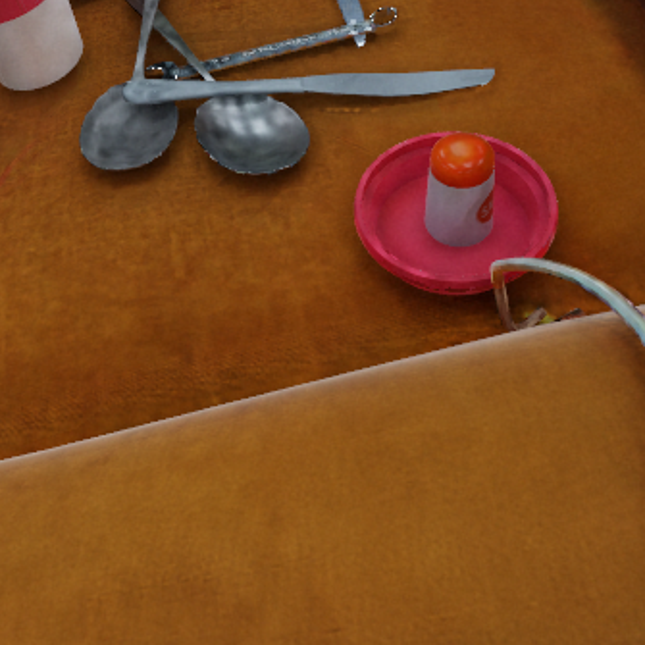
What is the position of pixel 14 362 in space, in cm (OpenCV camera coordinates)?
(-16.4, 2.2, 45.2)

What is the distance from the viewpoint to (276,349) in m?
0.45

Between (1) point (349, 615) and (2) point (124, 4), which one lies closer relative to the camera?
(1) point (349, 615)

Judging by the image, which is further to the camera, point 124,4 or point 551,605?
point 124,4

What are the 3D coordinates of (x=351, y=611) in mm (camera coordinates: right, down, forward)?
(5, 67, 224)

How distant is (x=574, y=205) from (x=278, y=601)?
31.4 cm

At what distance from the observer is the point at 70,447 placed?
29.3cm

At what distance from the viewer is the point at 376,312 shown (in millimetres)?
451

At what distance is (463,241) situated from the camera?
45.5cm

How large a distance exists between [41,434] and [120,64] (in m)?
0.28

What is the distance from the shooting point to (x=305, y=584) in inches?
8.96

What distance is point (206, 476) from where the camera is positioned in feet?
0.83

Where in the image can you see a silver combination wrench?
(262,52)

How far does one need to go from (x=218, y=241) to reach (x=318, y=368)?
0.09 m

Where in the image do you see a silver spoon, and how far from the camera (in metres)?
(118, 147), 0.519 metres

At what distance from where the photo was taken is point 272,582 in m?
0.23

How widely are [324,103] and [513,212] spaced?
136 millimetres

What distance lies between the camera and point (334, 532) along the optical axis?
23.5cm
